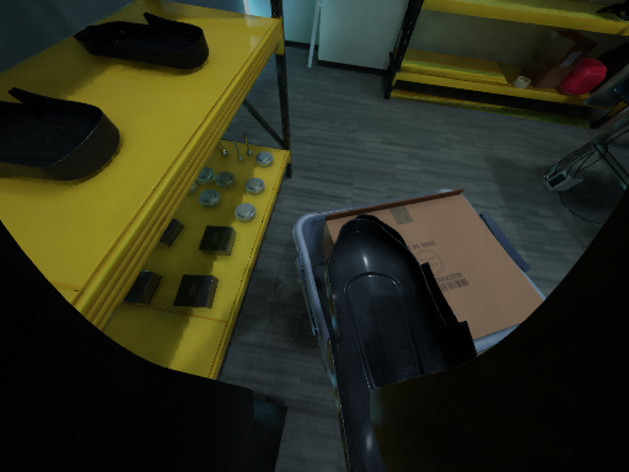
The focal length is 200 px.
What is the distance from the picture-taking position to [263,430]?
561 mm

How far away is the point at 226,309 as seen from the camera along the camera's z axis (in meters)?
0.733

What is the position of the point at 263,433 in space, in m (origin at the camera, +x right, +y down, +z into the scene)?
(-0.142, 0.548, 0.548)

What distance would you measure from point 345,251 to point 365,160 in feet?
4.428

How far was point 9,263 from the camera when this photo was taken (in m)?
0.019

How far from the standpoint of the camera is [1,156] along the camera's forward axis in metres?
0.316

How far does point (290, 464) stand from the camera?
0.716m

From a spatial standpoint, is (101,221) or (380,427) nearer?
(380,427)

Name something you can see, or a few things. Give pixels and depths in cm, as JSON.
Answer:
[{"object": "black tray", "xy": [37, 127], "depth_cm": 34.6}]

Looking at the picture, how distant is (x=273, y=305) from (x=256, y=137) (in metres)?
1.260

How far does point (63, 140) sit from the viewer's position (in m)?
0.338

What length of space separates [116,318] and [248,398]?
0.953 metres

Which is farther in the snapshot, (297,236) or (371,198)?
(371,198)

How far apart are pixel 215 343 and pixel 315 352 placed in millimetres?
426

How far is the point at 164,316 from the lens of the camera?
0.711 metres

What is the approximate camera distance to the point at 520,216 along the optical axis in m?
1.304

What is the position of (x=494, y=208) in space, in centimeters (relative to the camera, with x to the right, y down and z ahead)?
(121.0, -18.6, 132.6)

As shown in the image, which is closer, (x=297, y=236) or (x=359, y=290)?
(x=359, y=290)
